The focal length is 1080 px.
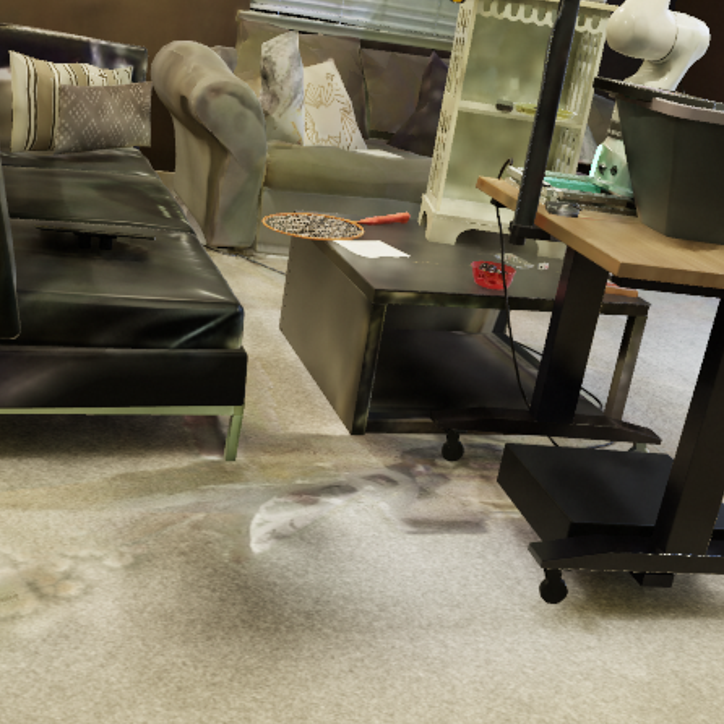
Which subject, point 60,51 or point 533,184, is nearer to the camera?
point 533,184

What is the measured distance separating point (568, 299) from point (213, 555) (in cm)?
106.3

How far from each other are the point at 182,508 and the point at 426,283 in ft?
2.912

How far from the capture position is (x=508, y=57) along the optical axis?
10.852ft

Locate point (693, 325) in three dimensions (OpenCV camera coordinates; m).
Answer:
(1.311, -0.145, 4.310)

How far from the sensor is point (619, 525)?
218.3cm

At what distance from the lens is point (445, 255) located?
3.097 meters

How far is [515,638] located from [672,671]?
0.291 metres

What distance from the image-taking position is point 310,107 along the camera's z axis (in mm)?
4472

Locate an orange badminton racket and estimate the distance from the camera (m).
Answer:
(403, 216), 3.383 m

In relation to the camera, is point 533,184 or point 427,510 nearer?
point 533,184

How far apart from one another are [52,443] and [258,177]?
189.6 cm

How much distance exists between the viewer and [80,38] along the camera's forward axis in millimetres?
3785

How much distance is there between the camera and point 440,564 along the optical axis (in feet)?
7.432

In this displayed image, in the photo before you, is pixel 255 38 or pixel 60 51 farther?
pixel 255 38

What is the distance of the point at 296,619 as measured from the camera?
6.555ft

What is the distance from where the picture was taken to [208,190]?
4232mm

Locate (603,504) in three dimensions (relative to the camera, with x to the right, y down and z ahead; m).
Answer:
(0.498, 0.293, 2.259)
